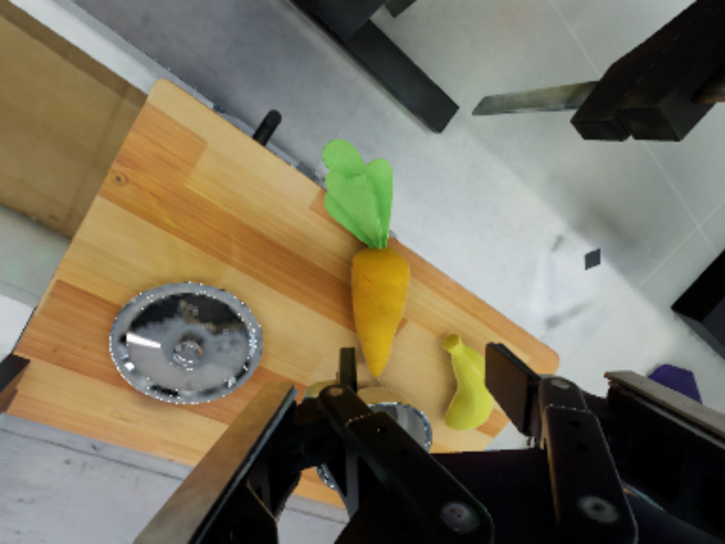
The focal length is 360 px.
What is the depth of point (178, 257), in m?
0.228
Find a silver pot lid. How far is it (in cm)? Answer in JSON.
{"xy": [210, 363], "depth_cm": 25.7}
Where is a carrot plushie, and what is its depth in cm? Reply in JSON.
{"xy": [361, 187], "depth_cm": 22.0}
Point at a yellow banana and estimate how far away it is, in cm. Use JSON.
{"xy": [465, 407], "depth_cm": 30.0}
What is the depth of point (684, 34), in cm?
15.7
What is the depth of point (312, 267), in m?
0.250
